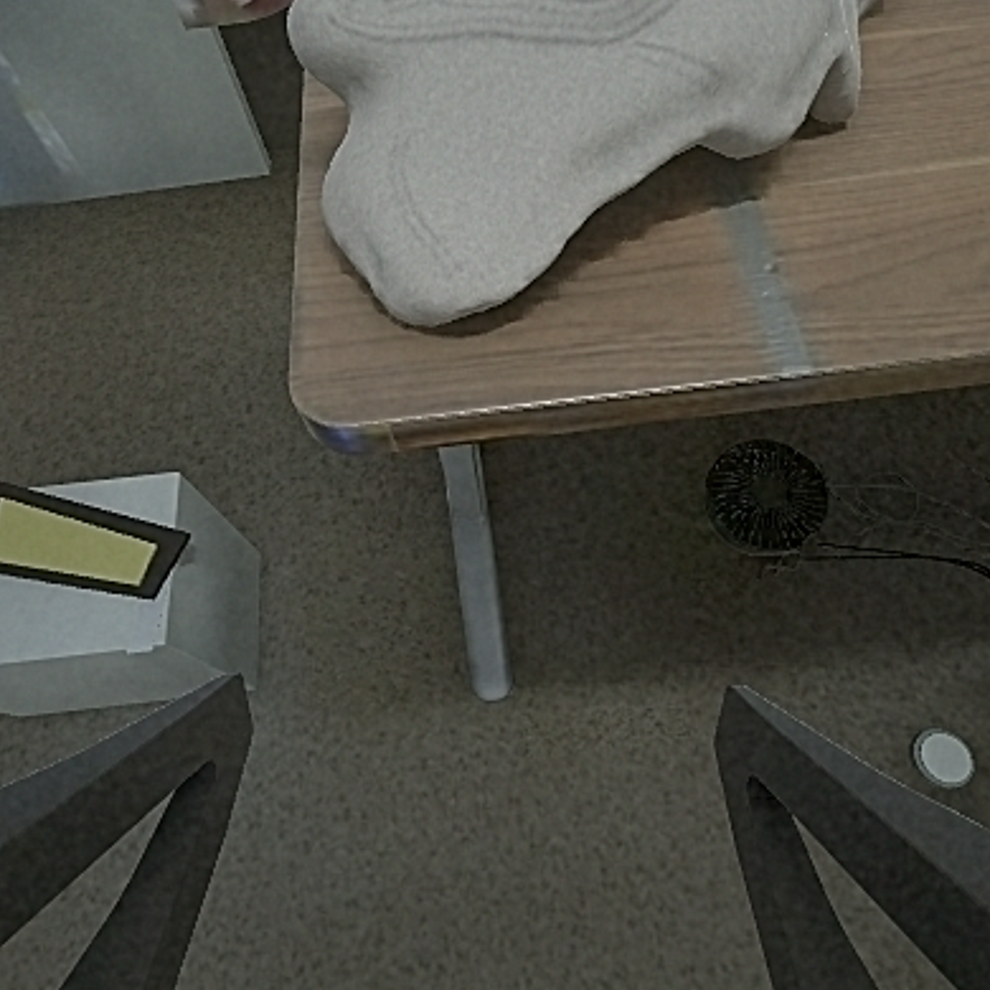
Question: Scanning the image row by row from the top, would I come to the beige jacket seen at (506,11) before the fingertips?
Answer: Yes.

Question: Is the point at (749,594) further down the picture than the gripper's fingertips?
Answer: No.

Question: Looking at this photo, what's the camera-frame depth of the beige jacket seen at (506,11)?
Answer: 26.0 cm.

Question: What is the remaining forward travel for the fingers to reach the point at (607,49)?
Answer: 23.2 cm.

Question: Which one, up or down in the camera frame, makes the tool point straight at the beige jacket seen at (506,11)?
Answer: Up.

